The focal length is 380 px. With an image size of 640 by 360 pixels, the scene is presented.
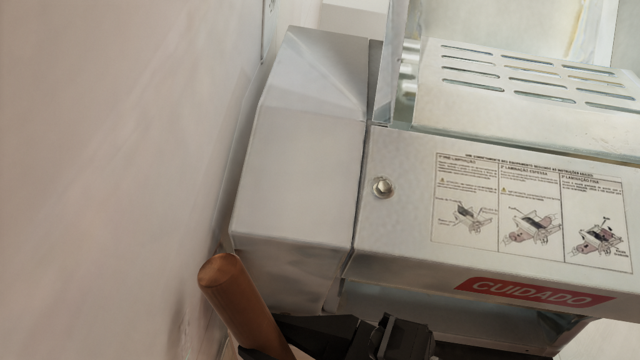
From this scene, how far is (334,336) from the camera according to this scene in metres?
0.27

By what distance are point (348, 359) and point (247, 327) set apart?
0.07 metres

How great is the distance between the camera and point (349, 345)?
0.29 metres

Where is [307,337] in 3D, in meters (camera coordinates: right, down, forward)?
(-0.010, 0.128, 0.311)

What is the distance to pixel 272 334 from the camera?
282 mm

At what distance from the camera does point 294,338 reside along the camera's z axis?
306 millimetres

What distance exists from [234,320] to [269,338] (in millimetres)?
39

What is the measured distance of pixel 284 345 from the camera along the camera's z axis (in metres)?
0.30

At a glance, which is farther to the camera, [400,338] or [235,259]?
[235,259]

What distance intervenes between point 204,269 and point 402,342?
131 millimetres

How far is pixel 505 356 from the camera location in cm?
57.4

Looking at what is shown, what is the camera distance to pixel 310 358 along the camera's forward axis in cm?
47.2

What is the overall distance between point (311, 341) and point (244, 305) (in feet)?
0.28

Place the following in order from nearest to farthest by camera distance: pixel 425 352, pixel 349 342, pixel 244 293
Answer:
1. pixel 425 352
2. pixel 244 293
3. pixel 349 342

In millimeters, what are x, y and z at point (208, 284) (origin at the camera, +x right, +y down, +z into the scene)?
(-70, 65, 239)

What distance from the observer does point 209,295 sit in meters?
0.24

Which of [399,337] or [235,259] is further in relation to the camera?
[235,259]
